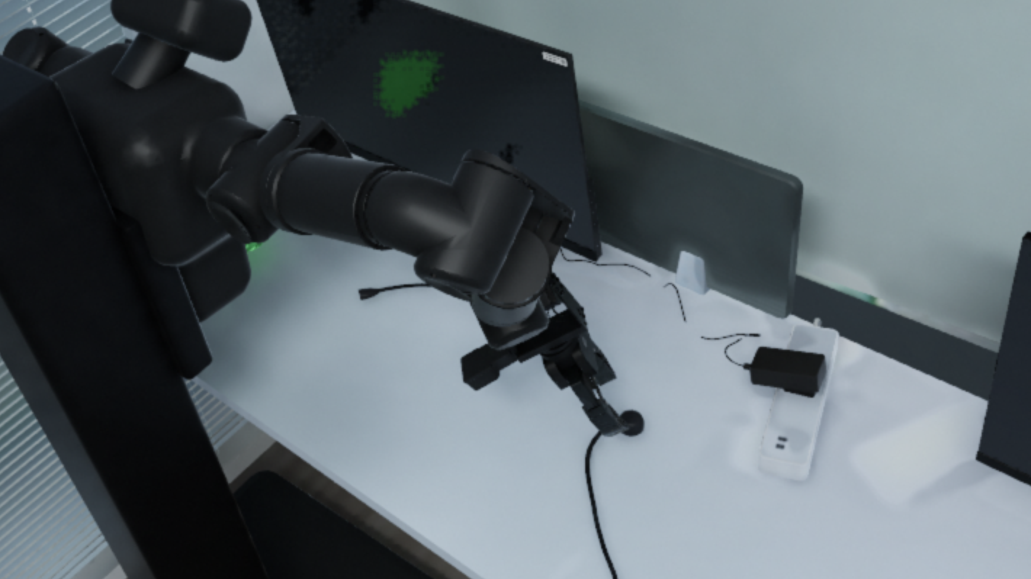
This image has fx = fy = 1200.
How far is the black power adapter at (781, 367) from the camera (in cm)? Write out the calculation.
Physical size ≈ 9.2 cm
Endpoints: (752, 360), (824, 378)
Apparent size = sqrt((824 - 752)^2 + (378 - 360)^2) = 74 px
Distance = focal length * physical size / apparent size = 1200 * 9.2 / 74 = 149.2 cm
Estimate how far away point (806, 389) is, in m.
1.568
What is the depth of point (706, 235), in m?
1.728
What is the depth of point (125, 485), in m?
1.596
